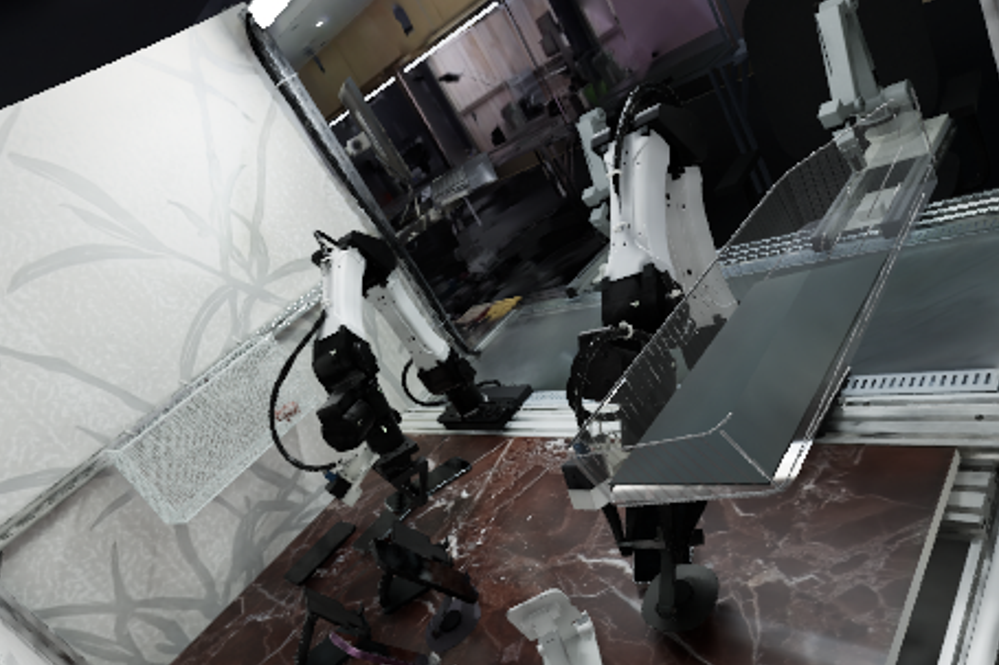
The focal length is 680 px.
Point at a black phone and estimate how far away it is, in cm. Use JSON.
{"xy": [464, 589], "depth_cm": 87.1}
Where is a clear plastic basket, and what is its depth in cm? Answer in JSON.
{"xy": [817, 224], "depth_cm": 56.3}
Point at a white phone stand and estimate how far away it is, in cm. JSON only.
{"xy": [574, 644], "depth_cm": 75.6}
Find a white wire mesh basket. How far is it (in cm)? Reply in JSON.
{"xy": [137, 486], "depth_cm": 122.2}
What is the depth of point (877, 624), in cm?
60.2
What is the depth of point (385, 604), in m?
0.997
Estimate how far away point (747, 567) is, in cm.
72.9
